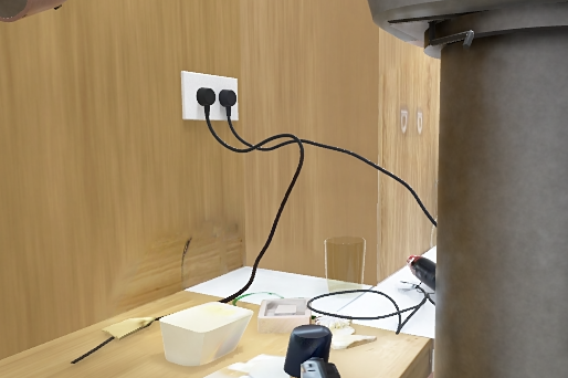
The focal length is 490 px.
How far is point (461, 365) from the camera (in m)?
0.389
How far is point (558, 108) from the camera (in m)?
0.332
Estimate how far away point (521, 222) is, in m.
0.347
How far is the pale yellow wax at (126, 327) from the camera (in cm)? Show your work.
Actual size: about 6.8 cm
Edge pixels: (109, 334), (155, 318)
Size in the image = sqrt((155 - 109)^2 + (334 - 318)^2) = 49 px
Distance = focal length * actual size / size in the image = 490 * 6.8 / 49 = 68.0 cm
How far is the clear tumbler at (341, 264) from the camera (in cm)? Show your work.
Actual size: about 7.1 cm
Edge pixels: (324, 264), (364, 264)
Size in the image = 364 - 324 = 40 px
Distance = focal length * actual size / size in the image = 490 * 7.1 / 40 = 87.0 cm
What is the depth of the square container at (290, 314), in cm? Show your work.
Actual size: about 8.0 cm
Edge pixels: (257, 316), (311, 314)
Size in the image = sqrt((311 - 257)^2 + (316 - 314)^2) = 54 px
Distance = focal length * actual size / size in the image = 490 * 8.0 / 54 = 72.6 cm
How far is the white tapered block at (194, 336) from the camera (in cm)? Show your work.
Actual size: about 11.2 cm
Edge pixels: (163, 346), (249, 320)
Size in the image = sqrt((249 - 163)^2 + (346 - 320)^2) = 90 px
Distance = focal length * actual size / size in the image = 490 * 11.2 / 90 = 61.0 cm
